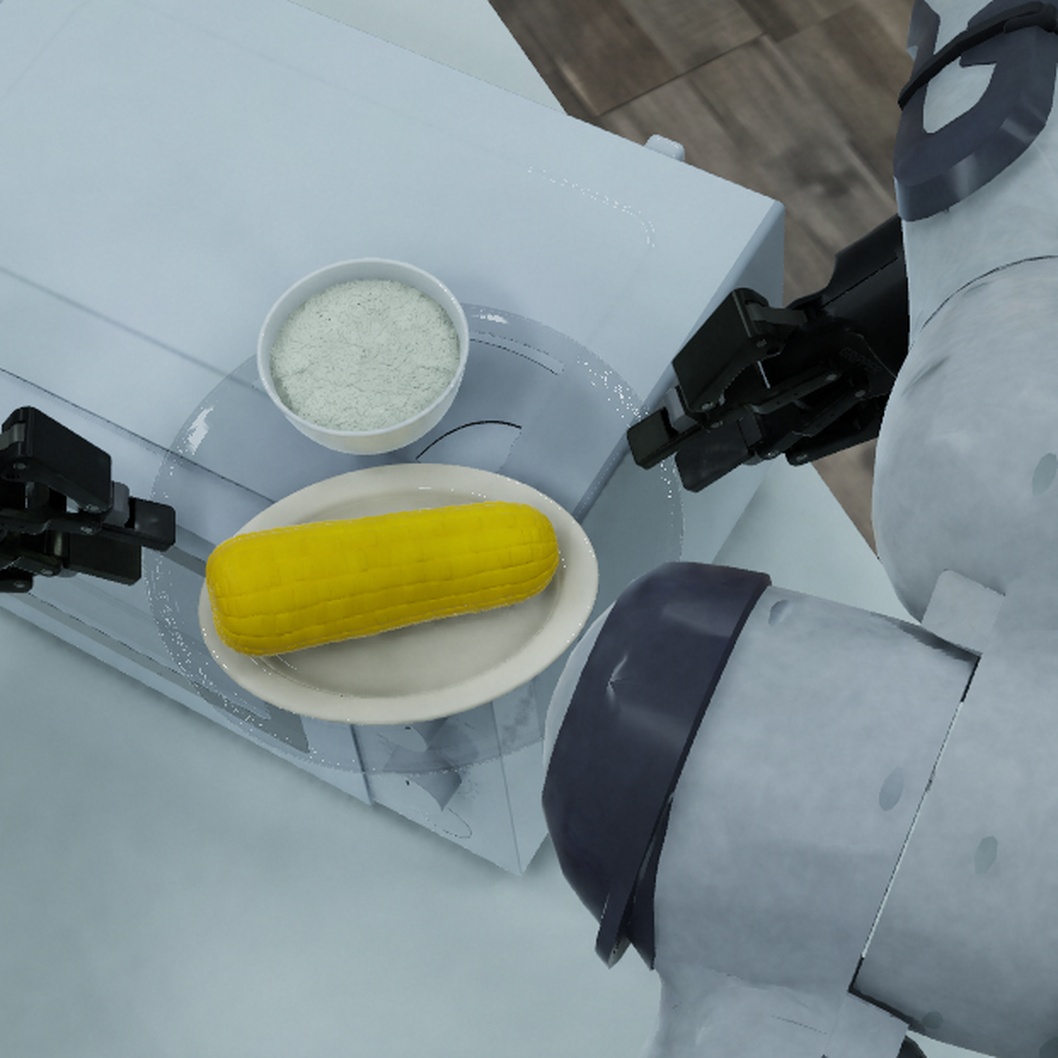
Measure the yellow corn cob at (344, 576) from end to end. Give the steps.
True span ≈ 15.7 cm
Opposite edges: (211, 603), (555, 535)
Apparent span = √((555 - 211)² + (603 - 535)²) = 351 px
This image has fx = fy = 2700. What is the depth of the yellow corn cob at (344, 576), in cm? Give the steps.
Distance = focal length × true span / apparent span = 2700 × 15.7 / 351 = 120.8 cm
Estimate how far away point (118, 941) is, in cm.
146.1
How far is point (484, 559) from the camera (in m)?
1.20
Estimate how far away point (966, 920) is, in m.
0.72
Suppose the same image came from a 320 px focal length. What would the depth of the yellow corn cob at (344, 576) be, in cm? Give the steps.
Distance = focal length × true span / apparent span = 320 × 15.7 / 351 = 14.3 cm
